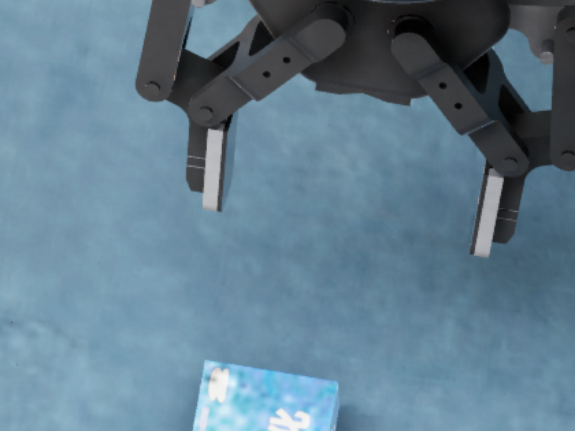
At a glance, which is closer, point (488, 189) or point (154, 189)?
point (488, 189)

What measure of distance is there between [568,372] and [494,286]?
0.047m

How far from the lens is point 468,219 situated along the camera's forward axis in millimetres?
908

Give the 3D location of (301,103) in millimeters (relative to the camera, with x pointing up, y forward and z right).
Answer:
(48, 922, 6)

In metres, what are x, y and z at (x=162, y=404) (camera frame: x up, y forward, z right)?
(-0.078, 0.892, -0.052)

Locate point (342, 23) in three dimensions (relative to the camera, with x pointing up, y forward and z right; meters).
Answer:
(0.059, 0.666, 0.017)

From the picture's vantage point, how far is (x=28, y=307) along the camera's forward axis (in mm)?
903

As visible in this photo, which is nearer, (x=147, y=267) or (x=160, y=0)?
(x=160, y=0)

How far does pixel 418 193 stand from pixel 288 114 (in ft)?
0.215

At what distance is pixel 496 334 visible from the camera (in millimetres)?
896

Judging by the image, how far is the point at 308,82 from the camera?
0.924m

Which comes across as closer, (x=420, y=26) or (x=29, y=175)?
(x=420, y=26)

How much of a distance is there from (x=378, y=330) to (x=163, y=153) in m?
0.119

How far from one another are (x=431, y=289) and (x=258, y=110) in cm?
10.8

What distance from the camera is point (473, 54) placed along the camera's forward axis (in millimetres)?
674

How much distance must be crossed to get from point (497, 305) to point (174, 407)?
0.141 metres

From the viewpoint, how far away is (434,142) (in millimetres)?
917

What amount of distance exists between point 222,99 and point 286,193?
0.216m

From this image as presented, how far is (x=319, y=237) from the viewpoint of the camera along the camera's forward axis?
90.8cm

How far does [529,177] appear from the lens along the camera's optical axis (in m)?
0.913

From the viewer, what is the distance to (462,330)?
35.31 inches
